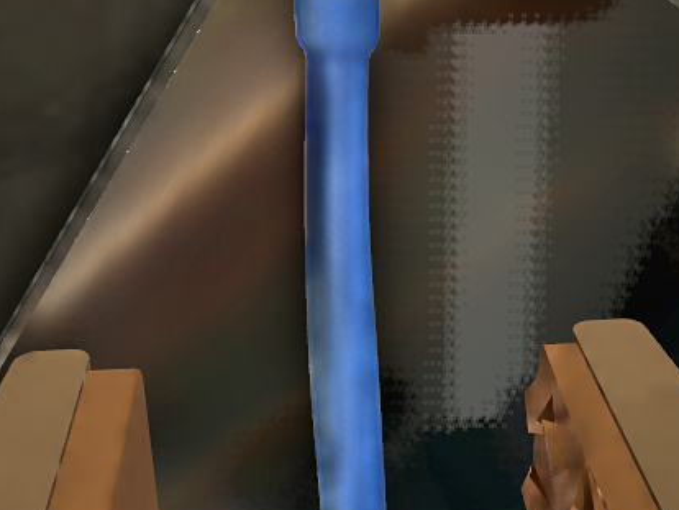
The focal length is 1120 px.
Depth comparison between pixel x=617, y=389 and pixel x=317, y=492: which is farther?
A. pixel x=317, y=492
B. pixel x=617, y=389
A. pixel x=317, y=492
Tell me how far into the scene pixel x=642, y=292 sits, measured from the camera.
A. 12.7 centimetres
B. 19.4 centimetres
A. 12.7 centimetres
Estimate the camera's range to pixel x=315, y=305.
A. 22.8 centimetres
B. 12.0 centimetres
B. 12.0 centimetres
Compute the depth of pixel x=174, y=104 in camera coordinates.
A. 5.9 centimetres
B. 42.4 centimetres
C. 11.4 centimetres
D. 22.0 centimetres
C. 11.4 centimetres
